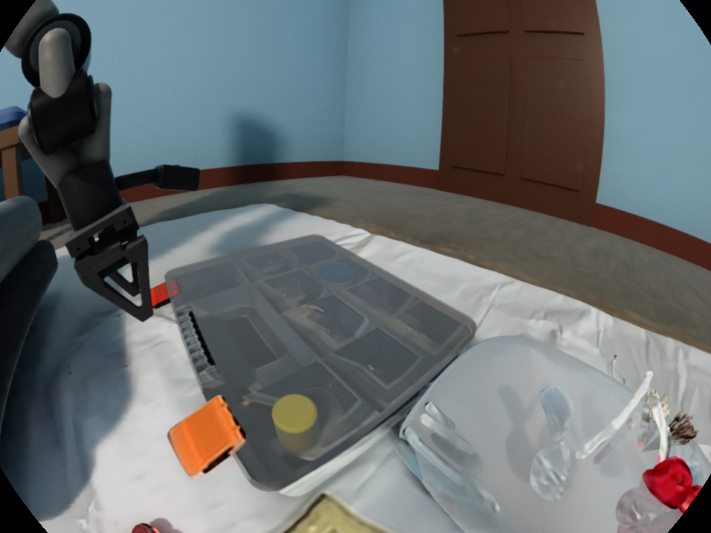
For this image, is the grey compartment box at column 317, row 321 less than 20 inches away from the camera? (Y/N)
Y
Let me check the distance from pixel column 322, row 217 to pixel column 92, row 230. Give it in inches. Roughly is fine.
28 inches
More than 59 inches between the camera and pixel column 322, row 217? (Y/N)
N
